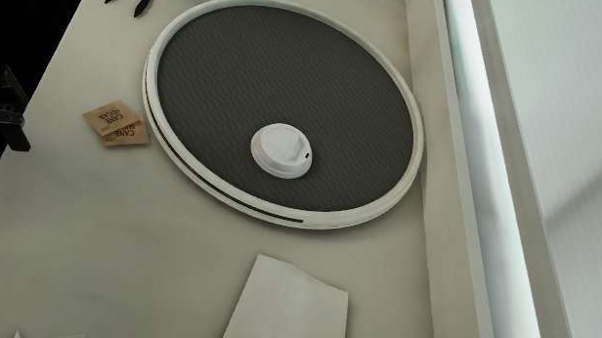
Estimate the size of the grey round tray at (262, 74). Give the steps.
Actual size ≈ 44.7 cm
Opposite edges: (152, 47), (414, 178)
Size in pixels = √((414 - 152)² + (178 - 47)²) = 293 px
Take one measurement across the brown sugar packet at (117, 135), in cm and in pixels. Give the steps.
Actual size ≈ 5.9 cm
Opposite edges: (102, 139), (145, 129)
Size in pixels = √((145 - 102)² + (139 - 129)²) = 44 px
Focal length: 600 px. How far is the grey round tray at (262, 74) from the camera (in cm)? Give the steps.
Distance = focal length · actual size / size in pixels = 600 · 44.7 / 293 = 91.5 cm
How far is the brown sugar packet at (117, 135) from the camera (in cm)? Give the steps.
Distance = focal length · actual size / size in pixels = 600 · 5.9 / 44 = 80.5 cm
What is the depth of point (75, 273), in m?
0.685
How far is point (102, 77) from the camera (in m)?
0.874
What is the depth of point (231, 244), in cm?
77.7
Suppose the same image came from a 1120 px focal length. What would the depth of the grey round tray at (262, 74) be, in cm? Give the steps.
Distance = focal length · actual size / size in pixels = 1120 · 44.7 / 293 = 170.9 cm
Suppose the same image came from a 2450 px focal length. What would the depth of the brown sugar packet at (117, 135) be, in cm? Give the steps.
Distance = focal length · actual size / size in pixels = 2450 · 5.9 / 44 = 328.5 cm
